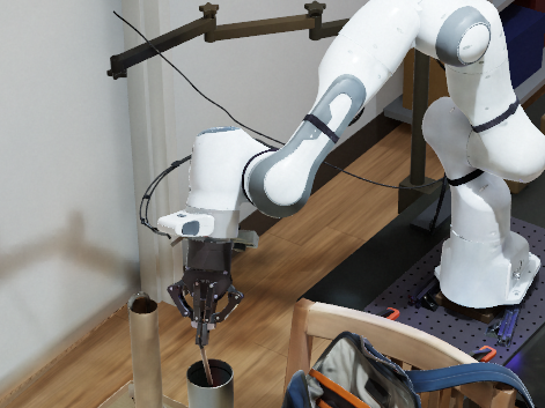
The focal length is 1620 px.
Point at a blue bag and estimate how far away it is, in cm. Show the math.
Location: (375, 387)
Edge pixels: (296, 373), (513, 373)
Apparent size = 513 − 296 = 217 px
Actual size ≈ 38.5 cm
Depth = focal length × actual size ÷ apparent size = 1620 × 38.5 ÷ 217 = 287.4 cm
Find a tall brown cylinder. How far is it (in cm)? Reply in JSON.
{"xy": [151, 403], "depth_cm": 282.9}
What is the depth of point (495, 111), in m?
2.86
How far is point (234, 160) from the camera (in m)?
2.61
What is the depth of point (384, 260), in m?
3.32
